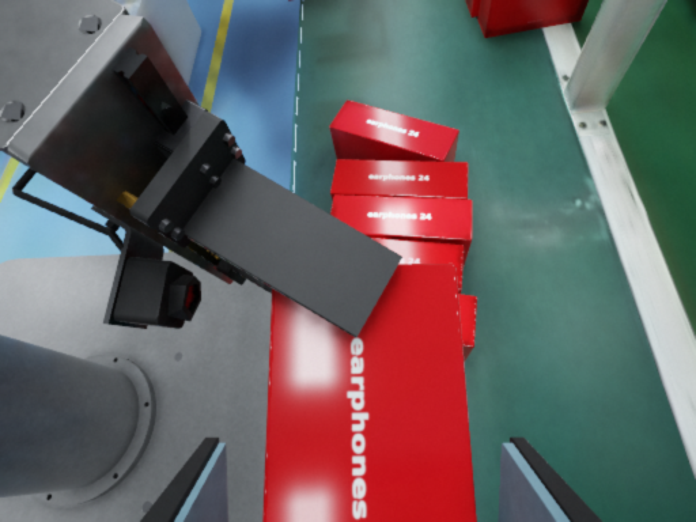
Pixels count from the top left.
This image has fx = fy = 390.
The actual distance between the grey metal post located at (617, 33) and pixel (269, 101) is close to 1218 millimeters.
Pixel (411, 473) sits 119 millimeters from the camera.
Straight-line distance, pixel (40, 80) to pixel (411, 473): 140 millimeters.
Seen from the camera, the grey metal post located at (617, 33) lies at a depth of 357 millimeters.
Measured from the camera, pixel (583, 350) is 333 millimeters away.
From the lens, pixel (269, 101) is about 1397 millimeters away.
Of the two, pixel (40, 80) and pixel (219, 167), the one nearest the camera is pixel (40, 80).
